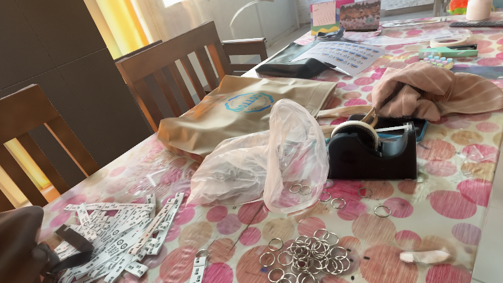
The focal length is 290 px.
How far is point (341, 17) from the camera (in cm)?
130.3
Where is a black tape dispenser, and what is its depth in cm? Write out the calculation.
Pixel: (382, 159)
Endpoints: (371, 178), (372, 127)
Size in the image = √((372 - 371)² + (178 - 127)²) = 51 px
True size ≈ 9.6 cm
Distance = focal length · true size / size in the image = 290 · 9.6 / 51 = 54.6 cm
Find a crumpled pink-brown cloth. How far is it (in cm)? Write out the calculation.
Pixel: (439, 86)
Endpoints: (434, 124), (440, 66)
Size in the image = √((440 - 434)² + (124 - 66)²) = 58 px
True size ≈ 12.7 cm
Distance = focal length · true size / size in the image = 290 · 12.7 / 58 = 63.5 cm
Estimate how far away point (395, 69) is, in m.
0.69
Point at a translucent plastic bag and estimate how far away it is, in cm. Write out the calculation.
Pixel: (254, 172)
Endpoints: (211, 152), (328, 157)
Size in the image = √((328 - 211)² + (157 - 152)²) = 117 px
True size ≈ 22.8 cm
Distance = focal length · true size / size in the image = 290 · 22.8 / 117 = 56.5 cm
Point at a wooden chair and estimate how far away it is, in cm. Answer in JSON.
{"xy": [181, 43], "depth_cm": 102.0}
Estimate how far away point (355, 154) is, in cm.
52.6
